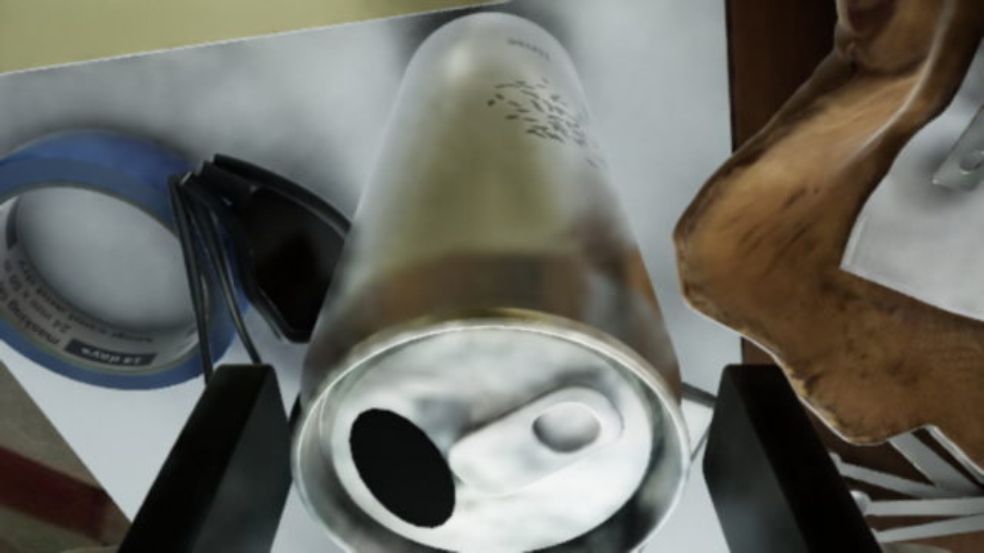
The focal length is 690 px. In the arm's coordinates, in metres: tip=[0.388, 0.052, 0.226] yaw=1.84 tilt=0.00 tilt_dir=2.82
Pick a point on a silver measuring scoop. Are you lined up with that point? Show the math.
Silver measuring scoop: at (966, 145)
Spot straight below the gripper: (493, 97)
Gap right in the image ≈ 0.127 m
Gap up in the image ≈ -0.002 m
Image right, in the arm's axes = (cos(yaw), sin(yaw)) = (cos(1.84), sin(1.84)) = (-0.266, 0.964)
Image up, in the arm's axes = (-sin(yaw), cos(yaw)) = (-0.964, -0.266)
Move = gap right × image right + gap up × image up = 0.127 × (-0.266, 0.964) + (-0.002) × (-0.964, -0.266) = (-0.032, 0.123) m
Target = tip + move = (0.388, 0.052) + (-0.032, 0.123) = (0.356, 0.175) m
Length of the move = √((-0.032)² + 0.123²) = 0.127 m
Lined up (within 0.02 m)? 0.127 ≥ 0.02, so no
